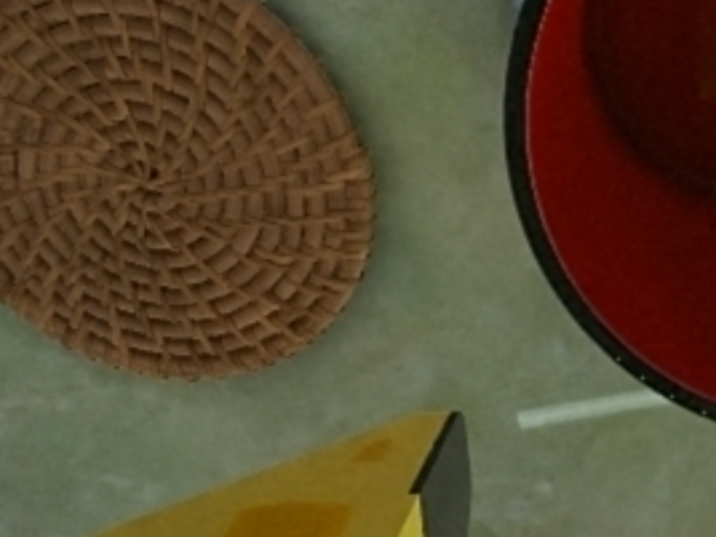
In this picture, how far from the camera is the brown coaster located at (x=89, y=100) (centimetres)?
21.3 cm
How far does the brown coaster located at (x=89, y=100) sit from point (x=73, y=415) (centimetres)?
9.4 cm
Which lies at a shorter distance from the camera: point (x=73, y=415) or point (x=666, y=345)?
point (x=666, y=345)
At what distance from the camera does point (x=174, y=17) appear (centimetres)?
19.9 cm
Could you check which is nearer to the camera, point (x=348, y=295) or point (x=108, y=420)?
point (x=348, y=295)
Distance of point (x=207, y=428) from the lens (centimetres)?
25.5 cm
Is the camera more than 20 cm away from point (x=204, y=447)? Answer yes or no.
yes
